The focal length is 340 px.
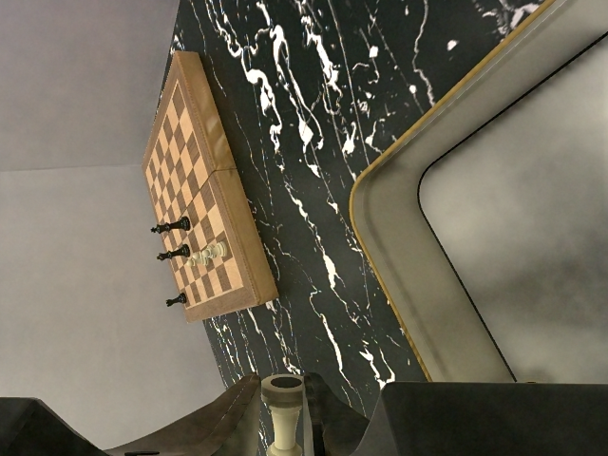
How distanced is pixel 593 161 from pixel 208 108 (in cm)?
33.4

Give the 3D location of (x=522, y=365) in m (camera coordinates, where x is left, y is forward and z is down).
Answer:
(-0.103, 0.160, 0.065)

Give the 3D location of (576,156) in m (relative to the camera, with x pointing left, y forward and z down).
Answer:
(-0.103, 0.128, -0.027)

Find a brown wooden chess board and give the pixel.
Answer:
(178, 184)

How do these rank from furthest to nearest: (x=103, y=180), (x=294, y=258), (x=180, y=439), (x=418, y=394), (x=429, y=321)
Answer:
(x=103, y=180) > (x=294, y=258) > (x=429, y=321) > (x=180, y=439) > (x=418, y=394)

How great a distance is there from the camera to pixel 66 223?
0.561m

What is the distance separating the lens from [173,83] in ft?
1.265

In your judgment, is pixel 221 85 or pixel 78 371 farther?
pixel 78 371

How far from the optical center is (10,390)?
45.8 centimetres

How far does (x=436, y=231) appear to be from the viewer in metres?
0.181

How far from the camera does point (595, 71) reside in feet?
0.391

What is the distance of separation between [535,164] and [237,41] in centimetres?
27.3

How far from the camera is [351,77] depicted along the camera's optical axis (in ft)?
0.697

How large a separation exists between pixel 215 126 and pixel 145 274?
342 mm

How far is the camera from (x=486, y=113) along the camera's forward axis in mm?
140

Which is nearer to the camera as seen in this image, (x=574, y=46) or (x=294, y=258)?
(x=574, y=46)

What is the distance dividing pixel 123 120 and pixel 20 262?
0.882 feet

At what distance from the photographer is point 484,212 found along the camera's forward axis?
159 millimetres
